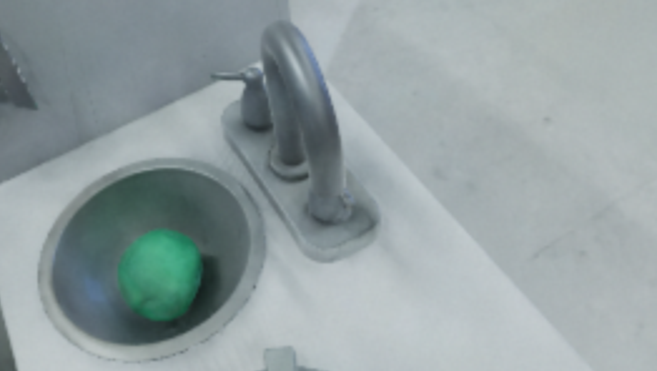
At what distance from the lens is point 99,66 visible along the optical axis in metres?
0.488

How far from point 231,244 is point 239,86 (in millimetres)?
138

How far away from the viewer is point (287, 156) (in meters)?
0.474

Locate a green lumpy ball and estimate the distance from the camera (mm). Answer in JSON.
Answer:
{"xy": [171, 261], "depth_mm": 474}

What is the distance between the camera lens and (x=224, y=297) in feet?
1.637

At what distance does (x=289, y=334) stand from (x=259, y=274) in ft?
0.150

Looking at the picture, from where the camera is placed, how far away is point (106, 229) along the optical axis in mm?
517

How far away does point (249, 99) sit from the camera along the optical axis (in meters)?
0.489

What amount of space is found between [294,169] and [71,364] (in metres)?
0.199

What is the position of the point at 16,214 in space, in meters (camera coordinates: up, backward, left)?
(-0.023, -0.494, 0.245)

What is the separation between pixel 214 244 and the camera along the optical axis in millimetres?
527

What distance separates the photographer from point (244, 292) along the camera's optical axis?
17.51 inches

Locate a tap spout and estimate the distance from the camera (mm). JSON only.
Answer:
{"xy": [282, 58], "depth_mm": 345}

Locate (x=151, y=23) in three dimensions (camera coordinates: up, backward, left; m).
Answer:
(0.123, -0.489, 0.135)

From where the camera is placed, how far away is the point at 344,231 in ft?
1.490

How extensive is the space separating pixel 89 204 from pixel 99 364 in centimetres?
13.2
